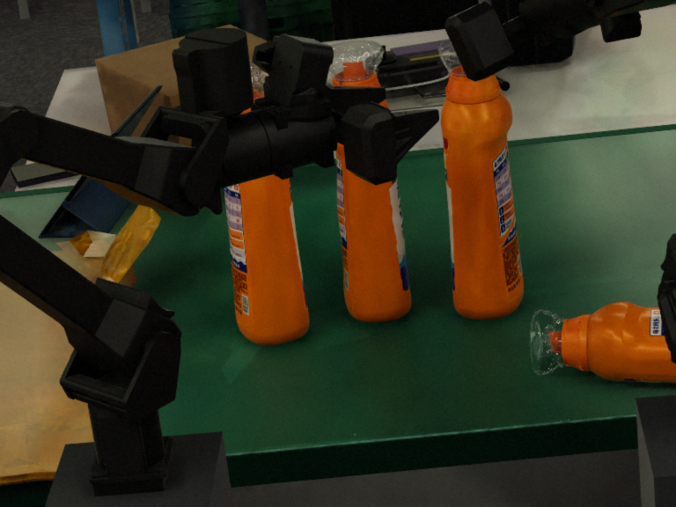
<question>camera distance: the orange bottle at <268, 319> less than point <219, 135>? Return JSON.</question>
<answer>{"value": false}</answer>
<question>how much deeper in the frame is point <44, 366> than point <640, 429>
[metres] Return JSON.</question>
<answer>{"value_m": 0.45}</answer>
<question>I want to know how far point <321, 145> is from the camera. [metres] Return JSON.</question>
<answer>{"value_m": 1.73}</answer>
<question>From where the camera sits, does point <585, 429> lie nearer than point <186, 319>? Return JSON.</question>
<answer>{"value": true}</answer>
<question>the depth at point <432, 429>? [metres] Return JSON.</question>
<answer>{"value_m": 1.94}</answer>
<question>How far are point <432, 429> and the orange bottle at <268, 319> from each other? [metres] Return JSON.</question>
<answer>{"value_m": 0.27}</answer>
